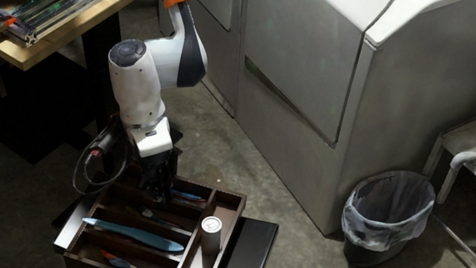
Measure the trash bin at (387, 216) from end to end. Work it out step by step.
Real span ~ 31.0 cm
Edge pixels: (388, 171), (388, 258)
Apparent span = 258 - 171 = 87 px
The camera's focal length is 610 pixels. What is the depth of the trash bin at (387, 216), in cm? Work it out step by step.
Depth = focal length * real span / apparent span = 610 * 31.0 / 87 = 217.4 cm
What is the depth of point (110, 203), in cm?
139.5
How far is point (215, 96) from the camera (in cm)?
263.1
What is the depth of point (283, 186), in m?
2.347
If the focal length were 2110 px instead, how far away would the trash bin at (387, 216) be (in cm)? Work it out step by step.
Depth = focal length * real span / apparent span = 2110 * 31.0 / 87 = 751.8 cm
